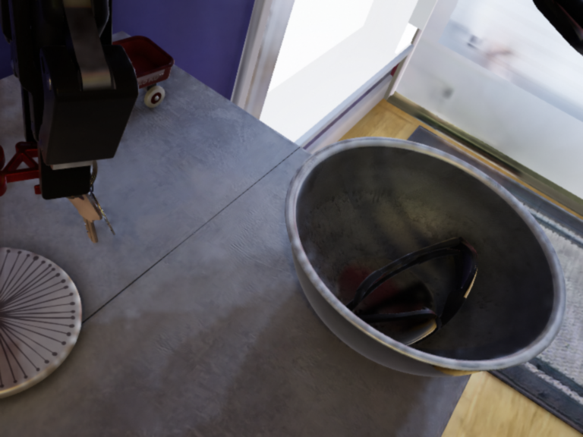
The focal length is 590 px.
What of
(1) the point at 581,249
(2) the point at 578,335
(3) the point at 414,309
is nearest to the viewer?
(3) the point at 414,309

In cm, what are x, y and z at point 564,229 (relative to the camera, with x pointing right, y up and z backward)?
(84.0, -3.4, -182.3)

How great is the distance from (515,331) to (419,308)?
7.3 centimetres

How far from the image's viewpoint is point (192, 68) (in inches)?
32.92

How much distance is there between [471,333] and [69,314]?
0.276m

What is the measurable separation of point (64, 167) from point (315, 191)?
219 millimetres

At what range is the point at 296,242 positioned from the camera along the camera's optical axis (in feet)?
1.178

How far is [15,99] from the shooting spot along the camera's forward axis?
19.27 inches

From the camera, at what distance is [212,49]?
0.856m

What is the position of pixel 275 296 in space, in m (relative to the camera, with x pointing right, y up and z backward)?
(-0.012, -0.056, -0.424)

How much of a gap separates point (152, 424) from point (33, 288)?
0.114 meters

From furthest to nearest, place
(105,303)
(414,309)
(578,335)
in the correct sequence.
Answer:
(578,335), (414,309), (105,303)

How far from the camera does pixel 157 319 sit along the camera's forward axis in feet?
1.270

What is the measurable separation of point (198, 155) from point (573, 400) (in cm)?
125.0

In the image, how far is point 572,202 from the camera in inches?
75.37

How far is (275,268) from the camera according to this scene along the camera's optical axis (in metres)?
0.442

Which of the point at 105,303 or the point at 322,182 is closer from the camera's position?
the point at 105,303

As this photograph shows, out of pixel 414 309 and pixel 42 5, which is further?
pixel 414 309

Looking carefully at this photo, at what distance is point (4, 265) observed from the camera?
37.4 cm

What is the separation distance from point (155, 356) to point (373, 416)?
14.4 cm

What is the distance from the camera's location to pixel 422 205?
482mm

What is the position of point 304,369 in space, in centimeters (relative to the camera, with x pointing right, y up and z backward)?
(0.8, -9.9, -39.1)

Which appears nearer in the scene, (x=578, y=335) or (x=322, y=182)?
(x=322, y=182)
